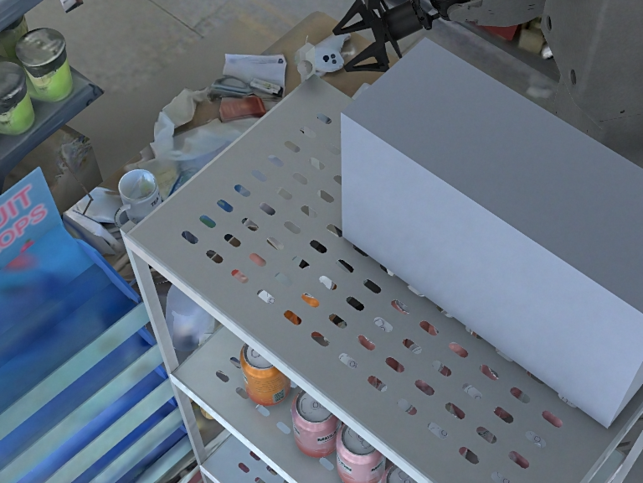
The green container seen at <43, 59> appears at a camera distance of 204.8 centimeters.
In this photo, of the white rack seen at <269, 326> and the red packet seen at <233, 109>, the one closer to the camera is the white rack.
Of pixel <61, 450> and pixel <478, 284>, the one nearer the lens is pixel <478, 284>.
